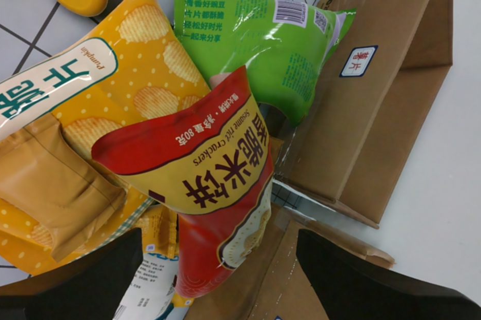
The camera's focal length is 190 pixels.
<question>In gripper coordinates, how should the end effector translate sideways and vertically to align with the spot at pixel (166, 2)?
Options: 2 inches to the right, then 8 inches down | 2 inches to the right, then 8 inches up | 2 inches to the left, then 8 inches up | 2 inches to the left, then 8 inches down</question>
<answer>2 inches to the left, then 8 inches up</answer>
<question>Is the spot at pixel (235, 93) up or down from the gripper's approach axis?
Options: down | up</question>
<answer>up</answer>
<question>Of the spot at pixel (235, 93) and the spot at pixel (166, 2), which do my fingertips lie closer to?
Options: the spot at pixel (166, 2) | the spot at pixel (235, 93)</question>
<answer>the spot at pixel (235, 93)</answer>
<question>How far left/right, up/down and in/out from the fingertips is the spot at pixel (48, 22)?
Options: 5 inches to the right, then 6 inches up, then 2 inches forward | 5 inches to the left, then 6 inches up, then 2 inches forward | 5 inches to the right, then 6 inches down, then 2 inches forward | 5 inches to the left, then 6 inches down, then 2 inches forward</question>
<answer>5 inches to the left, then 6 inches up, then 2 inches forward</answer>
